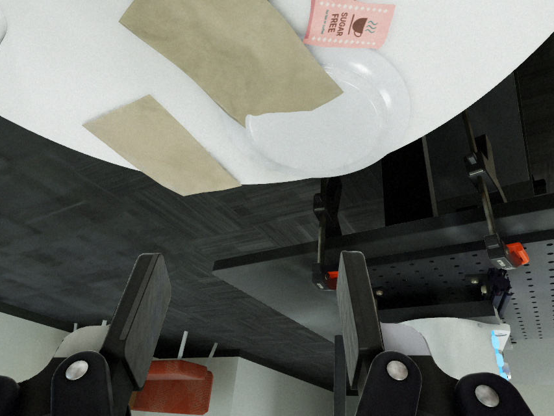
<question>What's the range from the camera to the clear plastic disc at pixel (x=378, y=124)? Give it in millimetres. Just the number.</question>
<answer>350</answer>
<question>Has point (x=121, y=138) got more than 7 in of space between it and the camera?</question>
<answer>yes</answer>
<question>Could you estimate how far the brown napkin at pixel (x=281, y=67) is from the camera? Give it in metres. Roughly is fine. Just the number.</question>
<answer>0.31</answer>
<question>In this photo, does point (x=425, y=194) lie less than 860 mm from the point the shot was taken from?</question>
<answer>yes</answer>
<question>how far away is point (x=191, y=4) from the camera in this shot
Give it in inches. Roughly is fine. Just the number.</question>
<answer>11</answer>
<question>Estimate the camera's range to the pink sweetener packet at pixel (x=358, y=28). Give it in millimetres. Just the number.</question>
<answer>280</answer>
